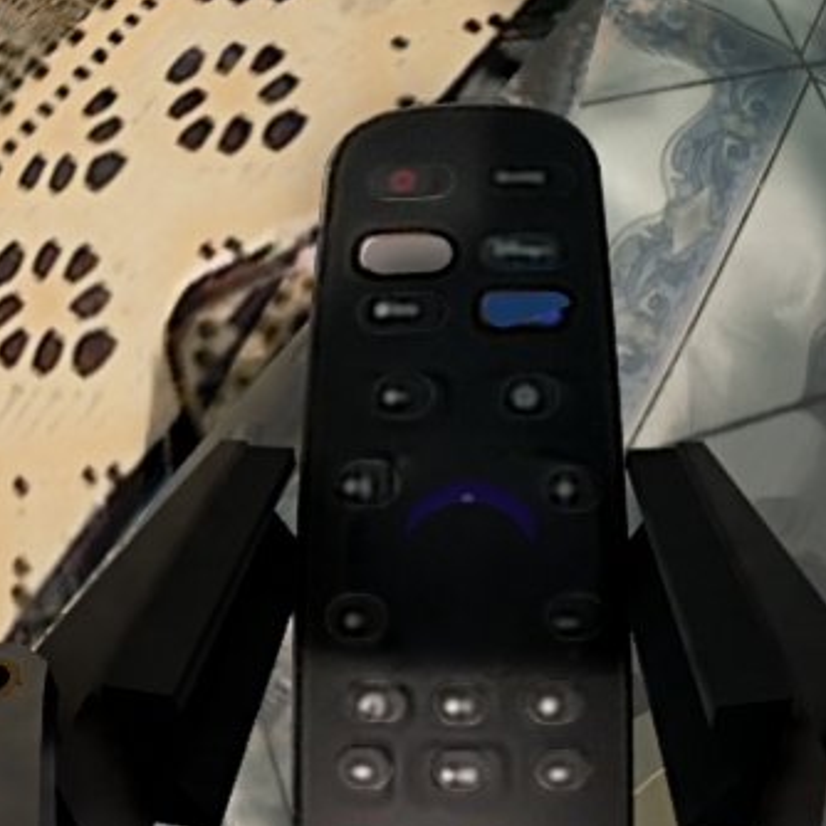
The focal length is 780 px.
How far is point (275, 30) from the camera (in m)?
0.156
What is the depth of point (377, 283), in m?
0.123
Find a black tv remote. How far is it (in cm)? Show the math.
Pixel: (523, 572)
Edges: (294, 565), (630, 565)
Span in pixels = 630 − 294 = 336 px
Actual span ≈ 4.9 cm
Distance = focal length × actual span / span in pixels = 780 × 4.9 / 336 = 11.4 cm
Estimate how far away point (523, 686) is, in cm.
10.3
